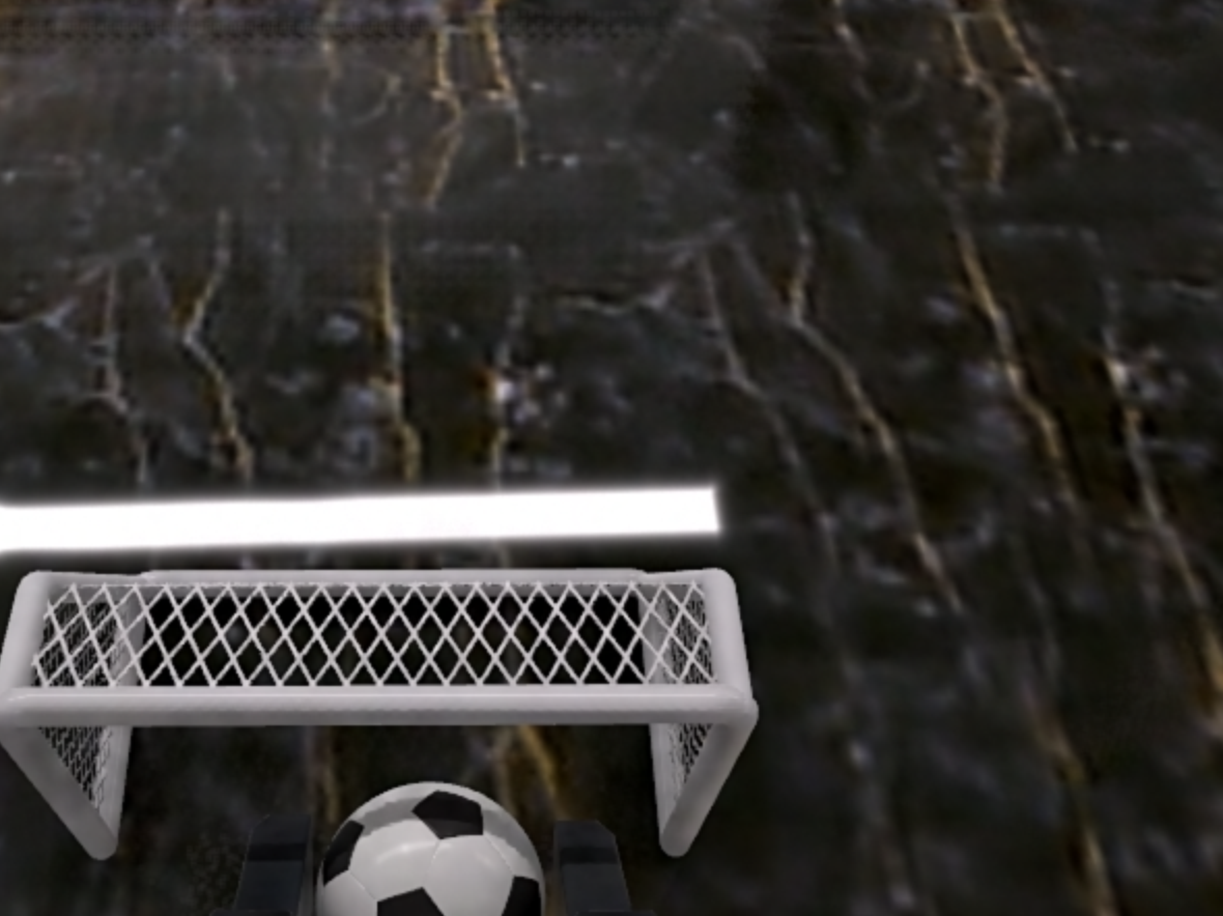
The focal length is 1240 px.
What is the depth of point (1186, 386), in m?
0.294
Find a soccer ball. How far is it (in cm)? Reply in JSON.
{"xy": [415, 892], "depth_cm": 17.9}
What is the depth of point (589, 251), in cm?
31.4
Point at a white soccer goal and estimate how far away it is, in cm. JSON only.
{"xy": [32, 749], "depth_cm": 18.8}
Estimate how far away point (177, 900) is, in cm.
23.4
